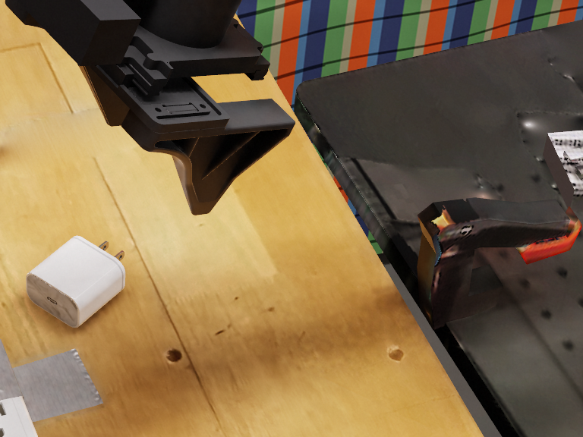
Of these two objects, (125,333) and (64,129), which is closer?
(125,333)

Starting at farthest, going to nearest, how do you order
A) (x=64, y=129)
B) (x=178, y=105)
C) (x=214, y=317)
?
(x=64, y=129)
(x=214, y=317)
(x=178, y=105)

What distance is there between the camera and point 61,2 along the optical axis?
2.912 feet

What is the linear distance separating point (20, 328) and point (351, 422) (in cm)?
20.5

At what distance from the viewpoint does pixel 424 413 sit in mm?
1155

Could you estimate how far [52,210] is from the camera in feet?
4.10

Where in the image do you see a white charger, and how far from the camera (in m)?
(90,274), 1.176 m

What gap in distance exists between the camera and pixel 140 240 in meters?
1.24

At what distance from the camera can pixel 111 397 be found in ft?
3.75

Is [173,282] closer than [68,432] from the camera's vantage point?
No

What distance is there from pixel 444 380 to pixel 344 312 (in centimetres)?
7.8

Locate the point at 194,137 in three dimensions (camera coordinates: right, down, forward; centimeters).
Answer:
(-4.6, -3.9, 94.8)

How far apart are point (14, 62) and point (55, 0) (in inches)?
18.43

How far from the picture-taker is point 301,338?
1189 mm

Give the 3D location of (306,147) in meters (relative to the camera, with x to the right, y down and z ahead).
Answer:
(0.010, -0.047, 1.313)

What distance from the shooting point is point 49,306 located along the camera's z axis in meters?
1.18

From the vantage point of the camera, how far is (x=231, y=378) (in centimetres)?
116.2

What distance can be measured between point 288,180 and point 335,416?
0.20 m
